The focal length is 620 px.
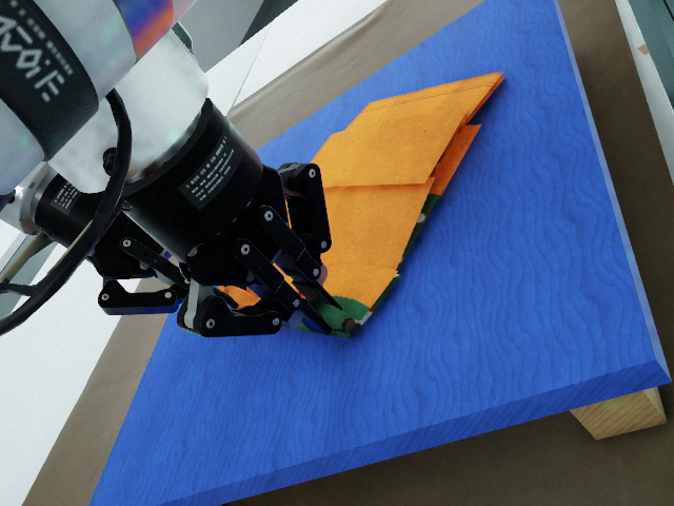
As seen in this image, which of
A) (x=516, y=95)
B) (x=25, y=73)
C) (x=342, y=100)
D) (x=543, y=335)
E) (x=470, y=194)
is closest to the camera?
(x=25, y=73)

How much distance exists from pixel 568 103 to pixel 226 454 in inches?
13.40

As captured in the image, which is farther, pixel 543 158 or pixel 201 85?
pixel 543 158

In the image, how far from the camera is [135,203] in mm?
314

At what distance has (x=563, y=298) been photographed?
325mm

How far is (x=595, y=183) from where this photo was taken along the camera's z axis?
0.364 metres

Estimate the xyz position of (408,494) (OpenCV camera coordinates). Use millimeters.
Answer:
(48, 164, 421)

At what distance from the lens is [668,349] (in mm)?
364

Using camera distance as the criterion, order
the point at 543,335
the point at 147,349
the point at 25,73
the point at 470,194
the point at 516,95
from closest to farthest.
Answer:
the point at 25,73 → the point at 543,335 → the point at 470,194 → the point at 516,95 → the point at 147,349

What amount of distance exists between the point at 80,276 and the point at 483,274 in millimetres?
1115

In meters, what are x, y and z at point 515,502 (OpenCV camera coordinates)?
(0.106, 0.148, 0.367)

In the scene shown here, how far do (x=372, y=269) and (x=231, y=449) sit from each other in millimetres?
159

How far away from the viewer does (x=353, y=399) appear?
38.4 centimetres

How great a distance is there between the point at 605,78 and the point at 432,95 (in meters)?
0.165

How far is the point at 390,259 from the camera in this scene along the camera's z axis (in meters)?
0.438

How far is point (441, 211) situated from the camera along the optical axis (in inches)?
17.72

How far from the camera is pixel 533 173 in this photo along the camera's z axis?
40.9 cm

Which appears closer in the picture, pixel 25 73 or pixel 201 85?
pixel 25 73

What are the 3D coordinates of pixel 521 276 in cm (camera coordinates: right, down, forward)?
(10.6, 1.4, 35.6)

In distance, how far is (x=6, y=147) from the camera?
17.5 cm

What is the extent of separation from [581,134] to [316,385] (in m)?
0.240

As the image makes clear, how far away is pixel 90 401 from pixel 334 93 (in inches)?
23.29

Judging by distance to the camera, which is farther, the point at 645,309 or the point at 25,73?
the point at 645,309
